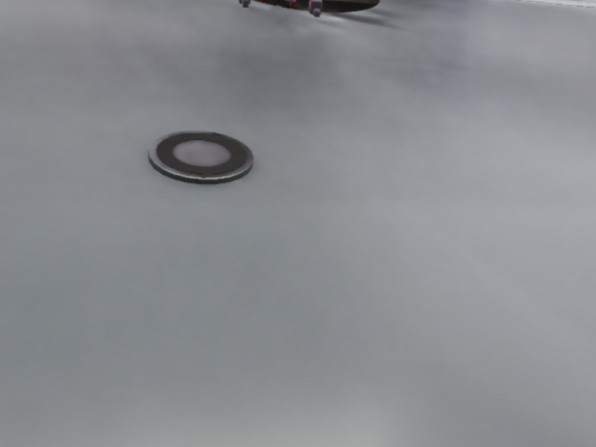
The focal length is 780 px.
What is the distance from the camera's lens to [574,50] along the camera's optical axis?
0.418 meters

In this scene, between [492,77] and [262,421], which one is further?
[492,77]

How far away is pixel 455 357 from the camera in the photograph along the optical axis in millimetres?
187

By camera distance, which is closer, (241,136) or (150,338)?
(150,338)

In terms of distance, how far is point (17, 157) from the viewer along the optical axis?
0.245 m

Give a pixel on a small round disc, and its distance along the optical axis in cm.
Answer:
(175, 163), 24.9 cm

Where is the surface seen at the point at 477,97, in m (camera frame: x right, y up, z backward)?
(0.079, 0.056, -0.338)

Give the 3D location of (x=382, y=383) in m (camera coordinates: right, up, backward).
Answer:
(0.019, -0.036, -0.176)

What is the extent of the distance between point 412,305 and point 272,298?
0.037 meters

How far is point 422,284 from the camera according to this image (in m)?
0.211

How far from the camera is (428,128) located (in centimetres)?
30.3

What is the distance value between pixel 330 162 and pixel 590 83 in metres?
0.176

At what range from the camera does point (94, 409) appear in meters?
0.161

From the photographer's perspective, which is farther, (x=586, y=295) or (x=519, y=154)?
(x=519, y=154)

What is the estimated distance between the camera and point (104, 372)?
0.559ft

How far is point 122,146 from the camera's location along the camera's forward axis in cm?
25.9

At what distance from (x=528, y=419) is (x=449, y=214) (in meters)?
0.089

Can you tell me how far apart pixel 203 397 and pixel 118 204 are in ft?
0.266
